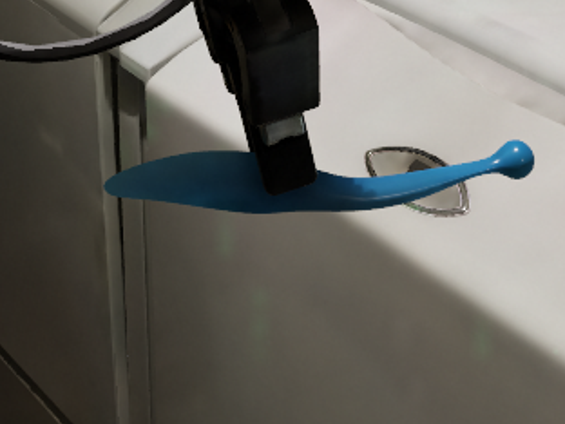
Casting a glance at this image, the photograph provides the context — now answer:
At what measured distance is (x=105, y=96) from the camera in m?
1.32

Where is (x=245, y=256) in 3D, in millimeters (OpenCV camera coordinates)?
(-25, 30, 1119)

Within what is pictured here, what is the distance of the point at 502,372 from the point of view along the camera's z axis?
89.7cm

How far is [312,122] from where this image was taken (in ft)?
3.50

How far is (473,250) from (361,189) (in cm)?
25.8

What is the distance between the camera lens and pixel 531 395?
2.884 ft

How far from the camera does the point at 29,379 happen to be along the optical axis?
1668mm

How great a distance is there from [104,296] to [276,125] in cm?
79.9

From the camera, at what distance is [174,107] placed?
115.7 centimetres

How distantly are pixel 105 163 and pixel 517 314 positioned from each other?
0.55 metres

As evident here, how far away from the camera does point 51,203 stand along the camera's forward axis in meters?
1.47

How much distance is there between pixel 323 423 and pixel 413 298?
15.8cm

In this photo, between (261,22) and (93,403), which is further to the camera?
(93,403)

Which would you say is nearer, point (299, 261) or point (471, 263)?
point (471, 263)

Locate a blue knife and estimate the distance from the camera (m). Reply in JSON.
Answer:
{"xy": [158, 178], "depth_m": 0.657}

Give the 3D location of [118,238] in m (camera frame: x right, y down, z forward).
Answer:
(-0.135, 0.022, 1.383)

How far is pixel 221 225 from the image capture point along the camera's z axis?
1138mm

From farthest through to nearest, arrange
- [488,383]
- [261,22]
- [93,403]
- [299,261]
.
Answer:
[93,403], [299,261], [488,383], [261,22]
